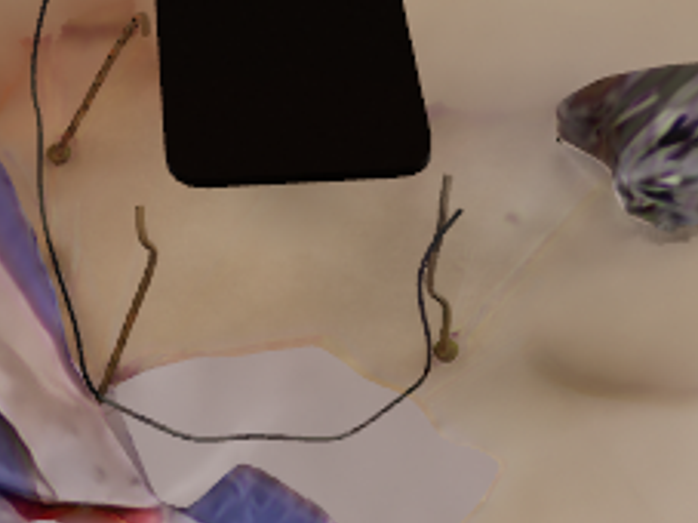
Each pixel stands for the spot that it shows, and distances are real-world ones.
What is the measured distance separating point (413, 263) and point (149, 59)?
379 millimetres

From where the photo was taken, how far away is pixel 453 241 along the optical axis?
4592 mm

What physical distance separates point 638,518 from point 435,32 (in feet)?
2.066

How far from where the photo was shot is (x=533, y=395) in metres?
4.482

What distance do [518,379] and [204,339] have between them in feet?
1.032

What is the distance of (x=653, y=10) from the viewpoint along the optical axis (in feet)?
15.627

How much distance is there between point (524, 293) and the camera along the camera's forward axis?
455.4cm

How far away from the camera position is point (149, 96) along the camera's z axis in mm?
4704

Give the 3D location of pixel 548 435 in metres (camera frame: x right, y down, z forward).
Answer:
(0.195, 0.170, 4.454)

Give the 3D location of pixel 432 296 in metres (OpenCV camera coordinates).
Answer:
(0.080, 0.034, 4.402)

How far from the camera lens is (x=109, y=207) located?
15.162 feet

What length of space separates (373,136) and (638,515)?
1.480 ft

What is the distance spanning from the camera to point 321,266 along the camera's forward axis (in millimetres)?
4576

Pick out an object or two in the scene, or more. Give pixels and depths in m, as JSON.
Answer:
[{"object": "light grey sheet", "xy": [364, 484], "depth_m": 4.415}, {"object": "black square panel", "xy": [250, 87], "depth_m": 4.354}]

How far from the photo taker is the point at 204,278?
4.568 metres
